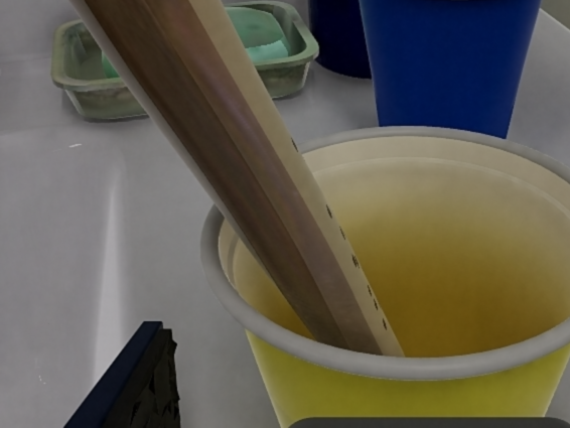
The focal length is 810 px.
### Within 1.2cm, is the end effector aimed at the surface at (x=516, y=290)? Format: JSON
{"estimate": false}

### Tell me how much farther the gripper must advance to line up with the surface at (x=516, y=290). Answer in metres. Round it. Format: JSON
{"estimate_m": 0.02}

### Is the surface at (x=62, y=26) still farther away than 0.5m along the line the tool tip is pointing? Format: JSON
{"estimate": false}

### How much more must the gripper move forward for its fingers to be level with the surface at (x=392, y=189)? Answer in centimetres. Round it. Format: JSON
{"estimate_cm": 3}

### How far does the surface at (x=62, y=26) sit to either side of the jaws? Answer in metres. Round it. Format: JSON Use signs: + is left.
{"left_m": 0.16}

